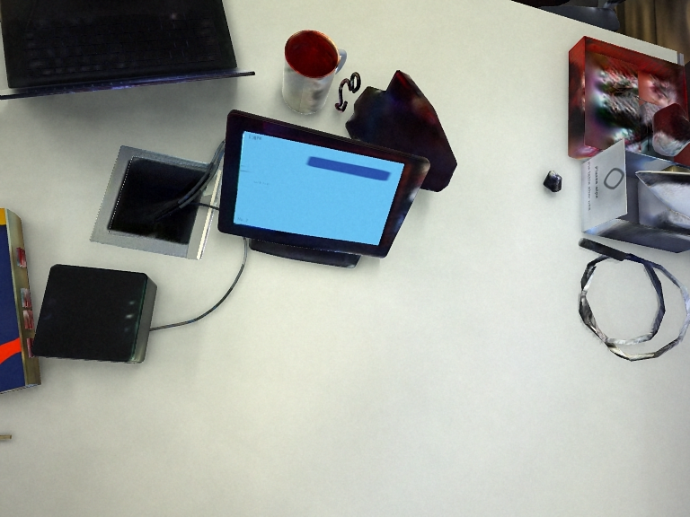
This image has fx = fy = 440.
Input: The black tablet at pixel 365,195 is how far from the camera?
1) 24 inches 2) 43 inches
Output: 1
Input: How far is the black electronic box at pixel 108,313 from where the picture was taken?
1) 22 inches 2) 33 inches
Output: 1
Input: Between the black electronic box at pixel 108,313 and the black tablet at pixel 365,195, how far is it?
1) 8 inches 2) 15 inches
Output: 2
